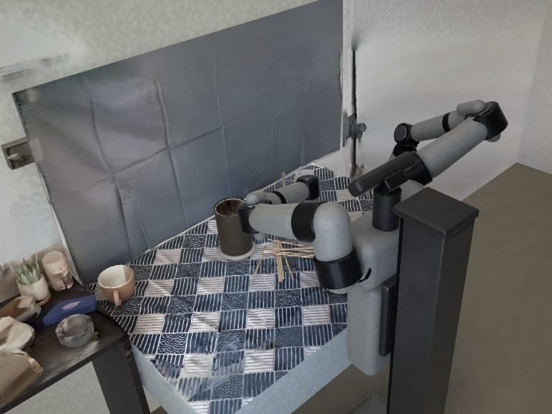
Let me know the depth of the spot at <89, 332>. Roughly is fine. Answer: 1.4 m
what depth is the round grey bowl located at <70, 328> at
Roughly is fine. Answer: 1.5 m
how far away is the potted plant located at <30, 278> from the camera in this shot
Roughly is fine. Answer: 1.5 m
the depth at the brown mug located at <118, 288>? Roughly is fine. Answer: 1.6 m
